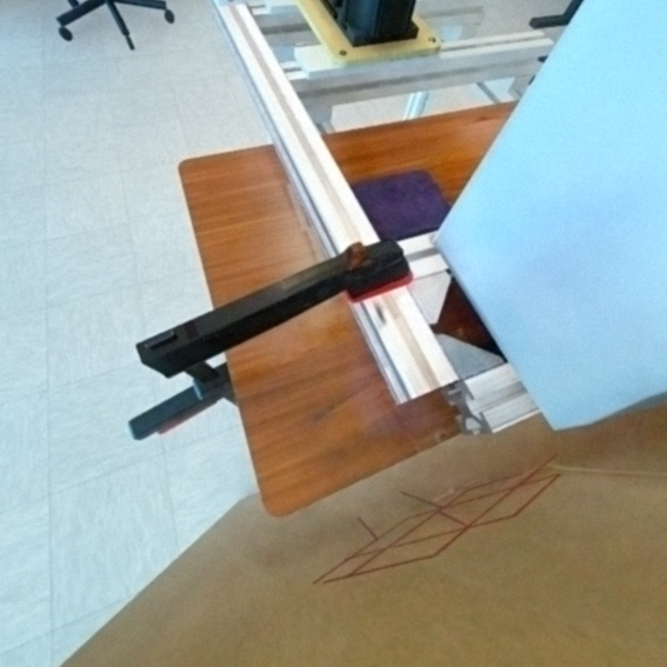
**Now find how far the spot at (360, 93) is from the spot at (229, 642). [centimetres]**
About 53.3 cm

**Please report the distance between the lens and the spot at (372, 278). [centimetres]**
About 22.7 cm

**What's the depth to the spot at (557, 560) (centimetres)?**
About 12.8 cm

